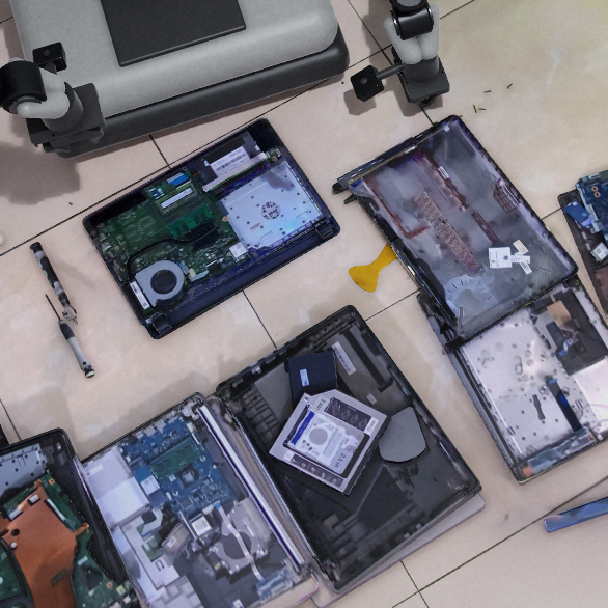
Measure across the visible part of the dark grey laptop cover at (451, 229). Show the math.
True span ≈ 21.4 cm
Opposite edges: (403, 264), (514, 185)
Span in pixels = √((514 - 403)² + (264 - 185)²) = 136 px
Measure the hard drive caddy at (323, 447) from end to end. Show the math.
True span ≈ 13.1 cm
Opposite edges: (308, 476), (352, 396)
Span in pixels = √((352 - 308)² + (476 - 396)²) = 91 px
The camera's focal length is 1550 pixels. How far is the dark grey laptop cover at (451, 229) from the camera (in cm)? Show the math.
Distance from the camera = focal length · true span / span in pixels = 1550 · 21.4 / 136 = 243.9 cm
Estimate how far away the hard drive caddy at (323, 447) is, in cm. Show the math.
Distance from the camera = focal length · true span / span in pixels = 1550 · 13.1 / 91 = 223.1 cm
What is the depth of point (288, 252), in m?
2.392
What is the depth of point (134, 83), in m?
2.329
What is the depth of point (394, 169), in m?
2.444
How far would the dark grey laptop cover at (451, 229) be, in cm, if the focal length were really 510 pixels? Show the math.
Distance from the camera = focal length · true span / span in pixels = 510 · 21.4 / 136 = 80.2 cm
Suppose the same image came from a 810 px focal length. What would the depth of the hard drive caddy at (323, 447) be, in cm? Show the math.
Distance from the camera = focal length · true span / span in pixels = 810 · 13.1 / 91 = 116.6 cm
